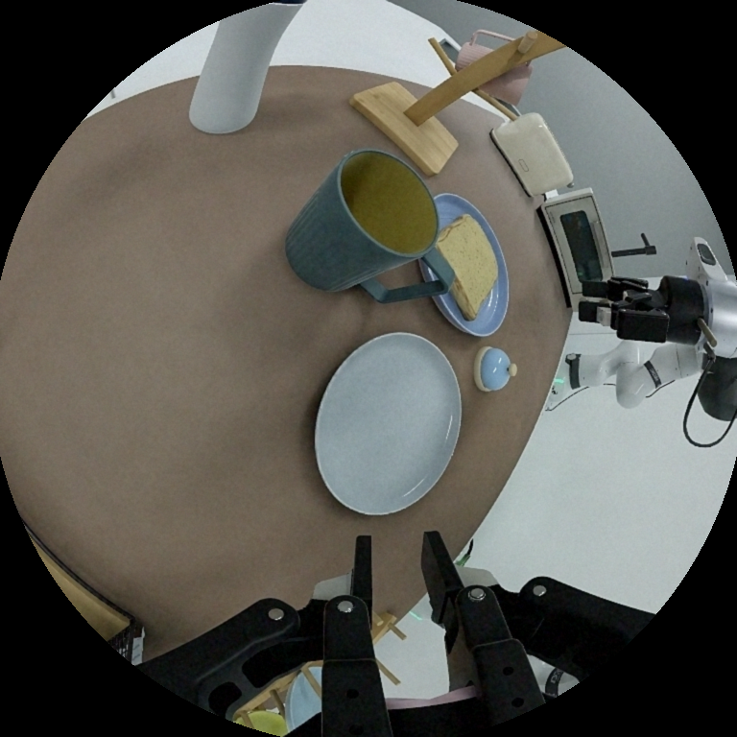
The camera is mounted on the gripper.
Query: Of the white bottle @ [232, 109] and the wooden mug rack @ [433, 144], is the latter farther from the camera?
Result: Yes.
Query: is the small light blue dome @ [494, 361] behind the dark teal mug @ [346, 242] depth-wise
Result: Yes.
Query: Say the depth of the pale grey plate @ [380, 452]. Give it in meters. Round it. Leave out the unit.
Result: 0.25
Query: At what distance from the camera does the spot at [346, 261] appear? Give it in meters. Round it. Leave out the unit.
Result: 0.15
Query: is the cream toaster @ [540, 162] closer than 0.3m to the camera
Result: No.
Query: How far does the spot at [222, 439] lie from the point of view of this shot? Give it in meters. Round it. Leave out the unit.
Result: 0.17
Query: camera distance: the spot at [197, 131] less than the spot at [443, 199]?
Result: Yes.
